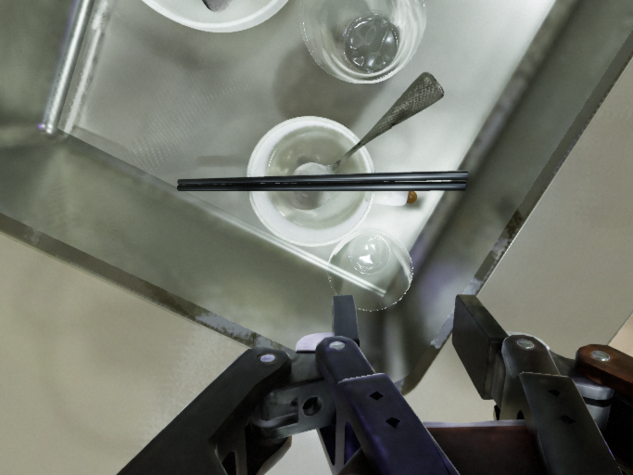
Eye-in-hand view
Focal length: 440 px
Q: Horizontal and vertical move so the jaws point at the black utensil at 324,187? Roughly is fine.
A: 1 in to the left, 1 in up
Q: distance gripper fingertips→the utensil at 424,90? Roughly is fine.
A: 7 in
Q: Check whether the end effector's approach axis comes within 2 in of the small glass at 369,280. Yes or no?
A: No
Q: Operator question: how far should I jog the arm left/right and up/down to center on the chopstick at 421,177? Roughly is fine.
A: 2 in to the right, 1 in up
